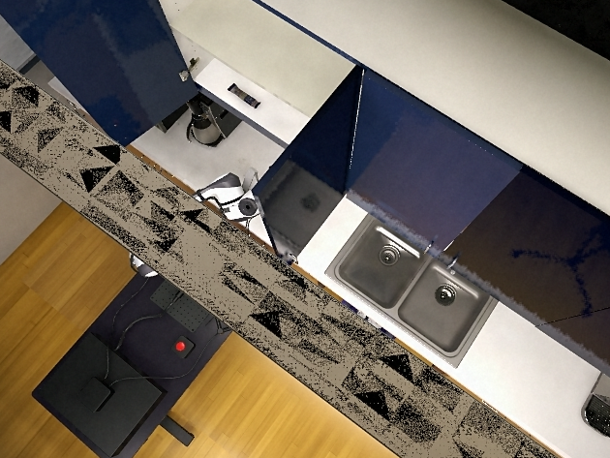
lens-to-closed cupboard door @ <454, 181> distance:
4.2 feet
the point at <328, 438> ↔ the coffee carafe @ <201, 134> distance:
6.8 feet
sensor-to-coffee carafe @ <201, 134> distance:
8.5 feet
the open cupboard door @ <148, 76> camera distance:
6.1 feet
